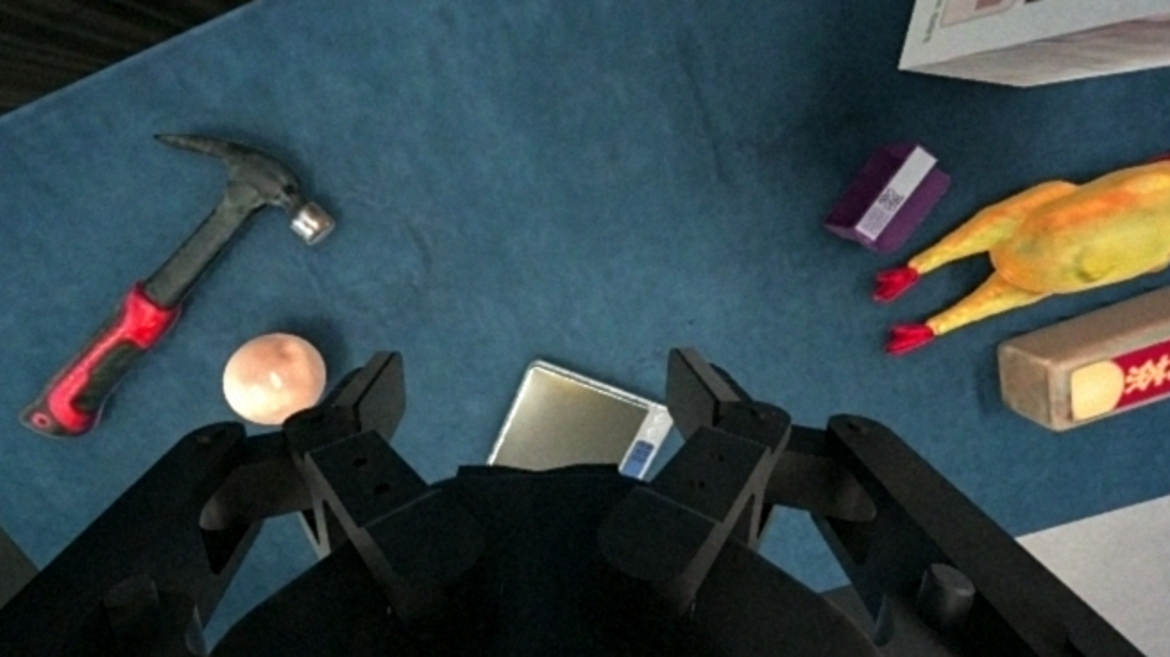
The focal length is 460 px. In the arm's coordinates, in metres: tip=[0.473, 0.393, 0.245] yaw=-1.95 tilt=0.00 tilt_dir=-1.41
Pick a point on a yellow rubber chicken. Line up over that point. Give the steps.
Yellow rubber chicken: at (1138, 212)
Where the gripper would land: (532, 261)
Gap right in the picture ≈ 0.354 m
Gap up in the picture ≈ 0.035 m
Picture right, in the arm's axes = (cos(yaw), sin(yaw)) = (cos(-1.95), sin(-1.95)) = (-0.370, -0.929)
Picture up, in the arm's axes = (-sin(yaw), cos(yaw)) = (0.929, -0.370)
Move = gap right × picture right + gap up × picture up = 0.354 × (-0.370, -0.929) + 0.035 × (0.929, -0.370) = (-0.098, -0.342) m
Goal = tip + move = (0.473, 0.393) + (-0.098, -0.342) = (0.375, 0.051) m
Distance to move = √((-0.098)² + (-0.342)²) = 0.356 m
Lined up before the move (within 0.02 m)? 0.356 ≥ 0.02, so no
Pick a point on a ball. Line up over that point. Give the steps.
Ball: at (263, 382)
Where the gripper would land: (532, 261)
Gap right in the picture ≈ -0.171 m
Gap up in the picture ≈ -0.063 m
Picture right, in the arm's axes = (cos(yaw), sin(yaw)) = (cos(-1.95), sin(-1.95)) = (-0.370, -0.929)
Picture up, in the arm's axes = (-sin(yaw), cos(yaw)) = (0.929, -0.370)
Move = gap right × picture right + gap up × picture up = -0.171 × (-0.370, -0.929) + (-0.063) × (0.929, -0.370) = (0.005, 0.182) m
Goal = tip + move = (0.473, 0.393) + (0.005, 0.182) = (0.478, 0.575) m
Distance to move = √(0.005² + 0.182²) = 0.182 m
Lined up before the move (within 0.02 m)? 0.182 ≥ 0.02, so no
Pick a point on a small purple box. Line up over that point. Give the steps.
Small purple box: at (913, 176)
Where the gripper would land: (532, 261)
Gap right in the picture ≈ 0.238 m
Gap up in the picture ≈ 0.056 m
Picture right, in the arm's axes = (cos(yaw), sin(yaw)) = (cos(-1.95), sin(-1.95)) = (-0.370, -0.929)
Picture up, in the arm's axes = (-sin(yaw), cos(yaw)) = (0.929, -0.370)
Move = gap right × picture right + gap up × picture up = 0.238 × (-0.370, -0.929) + 0.056 × (0.929, -0.370) = (-0.036, -0.242) m
Goal = tip + move = (0.473, 0.393) + (-0.036, -0.242) = (0.437, 0.151) m
Distance to move = √((-0.036)² + (-0.242)²) = 0.245 m
Lined up before the move (within 0.02 m)? 0.245 ≥ 0.02, so no
